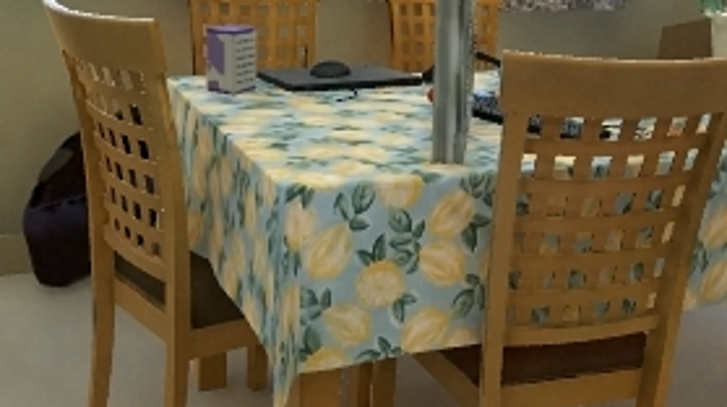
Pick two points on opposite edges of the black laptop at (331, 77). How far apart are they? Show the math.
Physical span ≈ 34.9 cm
Edge pixels: (266, 81), (411, 74)
Apparent span = sqrt((411 - 266)^2 + (81 - 74)^2) = 145 px
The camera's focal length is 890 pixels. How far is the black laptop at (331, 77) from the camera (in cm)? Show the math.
Distance from the camera = focal length * physical span / apparent span = 890 * 34.9 / 145 = 214.2 cm
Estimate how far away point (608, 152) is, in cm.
129.4
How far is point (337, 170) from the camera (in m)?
1.322
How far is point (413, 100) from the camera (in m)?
1.899
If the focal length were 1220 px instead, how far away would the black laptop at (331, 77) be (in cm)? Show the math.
Distance from the camera = focal length * physical span / apparent span = 1220 * 34.9 / 145 = 293.6 cm
